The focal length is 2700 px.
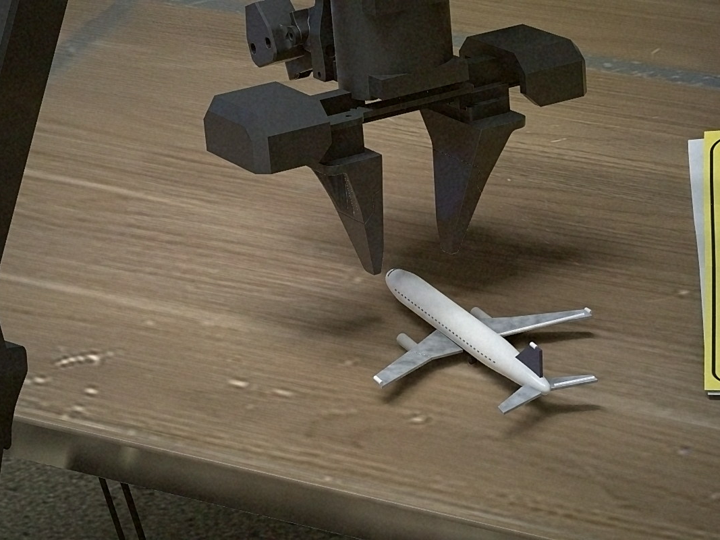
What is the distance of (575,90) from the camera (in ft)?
4.366

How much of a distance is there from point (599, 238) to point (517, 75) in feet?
0.388

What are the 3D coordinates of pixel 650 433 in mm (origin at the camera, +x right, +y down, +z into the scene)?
(134, 76, 1252)

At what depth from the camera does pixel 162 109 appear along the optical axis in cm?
156.5

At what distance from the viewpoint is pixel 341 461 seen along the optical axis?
123.9 cm

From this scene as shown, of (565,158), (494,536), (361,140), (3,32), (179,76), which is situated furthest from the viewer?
(179,76)

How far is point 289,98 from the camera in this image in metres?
1.275

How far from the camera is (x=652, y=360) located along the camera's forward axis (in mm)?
1308

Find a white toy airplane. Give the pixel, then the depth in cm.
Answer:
(492, 354), 128.5 cm

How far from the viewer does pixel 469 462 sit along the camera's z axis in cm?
123.5

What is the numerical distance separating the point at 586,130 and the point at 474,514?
386 millimetres

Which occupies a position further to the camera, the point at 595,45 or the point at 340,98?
the point at 595,45

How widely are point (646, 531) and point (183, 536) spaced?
1.533m

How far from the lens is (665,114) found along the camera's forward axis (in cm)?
154.2

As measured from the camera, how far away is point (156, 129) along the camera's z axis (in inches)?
60.71

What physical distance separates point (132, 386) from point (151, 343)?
0.041 metres

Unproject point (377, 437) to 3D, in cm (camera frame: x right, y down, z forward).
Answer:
(0.8, 7.8, 125.6)

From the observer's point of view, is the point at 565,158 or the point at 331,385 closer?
the point at 331,385
